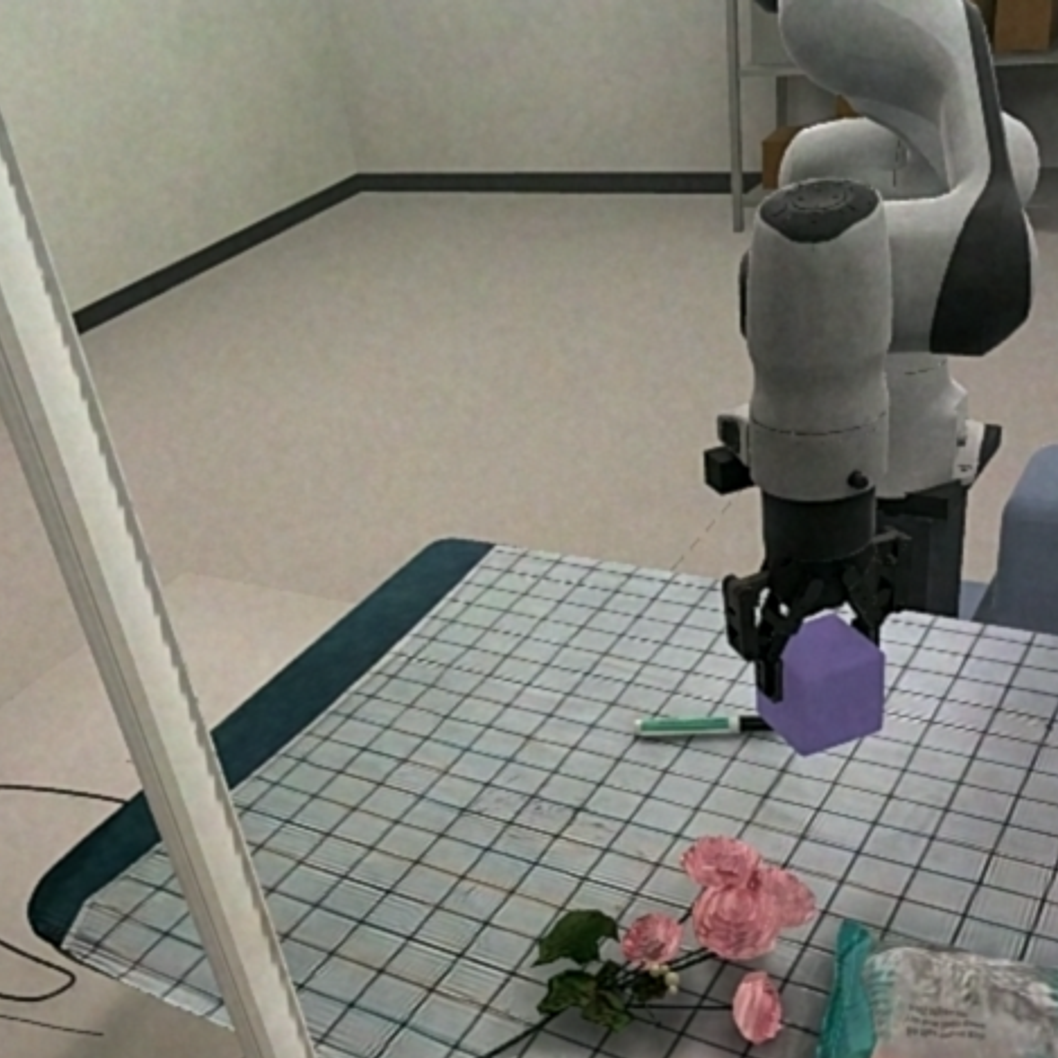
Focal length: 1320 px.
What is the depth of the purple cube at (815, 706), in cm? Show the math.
True size ≈ 9.3 cm
Endpoints: (786, 741), (871, 642)
Size in the image = √((871 − 786)² + (741 − 642)²) = 130 px
Depth = focal length × true size ÷ size in the image = 1320 × 9.3 ÷ 130 = 94.4 cm
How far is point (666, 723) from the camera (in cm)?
121.2
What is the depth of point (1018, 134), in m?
1.28
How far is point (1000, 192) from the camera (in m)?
0.83
